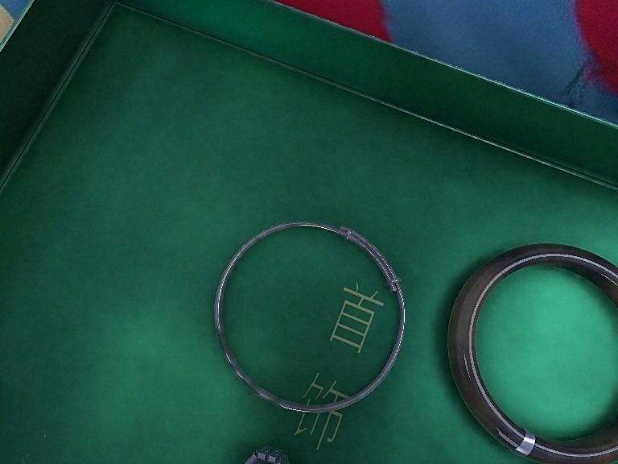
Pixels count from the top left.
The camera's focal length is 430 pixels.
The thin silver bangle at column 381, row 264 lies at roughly 159 mm from the camera.
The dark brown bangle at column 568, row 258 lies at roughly 153 mm from the camera.
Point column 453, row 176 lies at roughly 172 mm from the camera.
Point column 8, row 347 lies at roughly 155 mm from the camera.
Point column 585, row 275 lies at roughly 158 mm from the camera.
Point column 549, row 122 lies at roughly 153 mm from the camera.
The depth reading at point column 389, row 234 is 166 mm.
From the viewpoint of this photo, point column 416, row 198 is 169 mm away.
